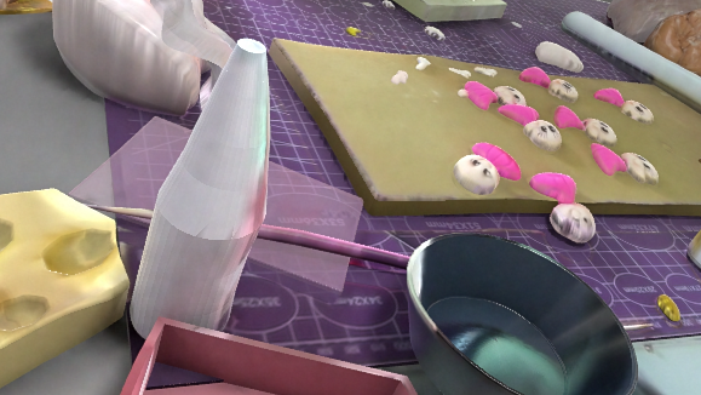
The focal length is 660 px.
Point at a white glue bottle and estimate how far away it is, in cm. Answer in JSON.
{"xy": [196, 264], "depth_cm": 18.2}
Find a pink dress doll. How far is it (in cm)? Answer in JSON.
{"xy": [580, 218], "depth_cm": 32.7}
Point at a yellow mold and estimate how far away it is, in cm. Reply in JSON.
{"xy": [26, 293], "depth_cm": 18.4}
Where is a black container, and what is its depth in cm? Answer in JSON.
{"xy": [570, 351], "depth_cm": 24.4}
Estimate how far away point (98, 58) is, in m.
0.29
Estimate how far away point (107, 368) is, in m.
0.19
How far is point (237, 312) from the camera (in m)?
0.22
